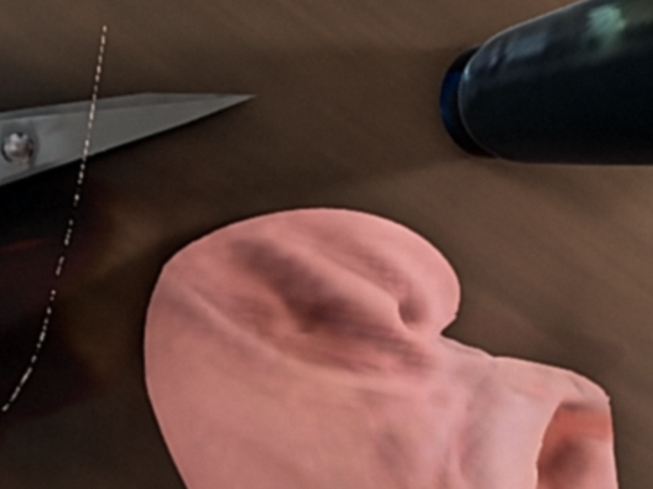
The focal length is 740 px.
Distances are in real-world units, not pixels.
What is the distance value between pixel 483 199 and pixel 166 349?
0.121 metres

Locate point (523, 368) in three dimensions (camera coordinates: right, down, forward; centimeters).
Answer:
(6.2, 4.0, 25.9)

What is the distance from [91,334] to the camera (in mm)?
204

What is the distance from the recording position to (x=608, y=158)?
7.75 inches

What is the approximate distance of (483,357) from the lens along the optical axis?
253 millimetres

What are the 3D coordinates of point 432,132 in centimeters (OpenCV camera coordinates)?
(3.2, -3.6, 24.5)

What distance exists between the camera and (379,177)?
23.9 cm

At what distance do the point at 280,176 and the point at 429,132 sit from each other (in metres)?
0.052

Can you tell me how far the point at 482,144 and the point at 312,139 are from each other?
0.050 metres

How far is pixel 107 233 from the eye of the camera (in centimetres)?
20.4

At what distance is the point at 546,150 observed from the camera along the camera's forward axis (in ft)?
0.689

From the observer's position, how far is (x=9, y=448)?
197mm

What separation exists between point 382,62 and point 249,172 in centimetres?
5.5

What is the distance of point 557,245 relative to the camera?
26.8 centimetres

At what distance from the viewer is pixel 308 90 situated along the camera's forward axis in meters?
0.226

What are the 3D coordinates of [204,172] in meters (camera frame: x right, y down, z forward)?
(-0.037, -0.022, 0.214)
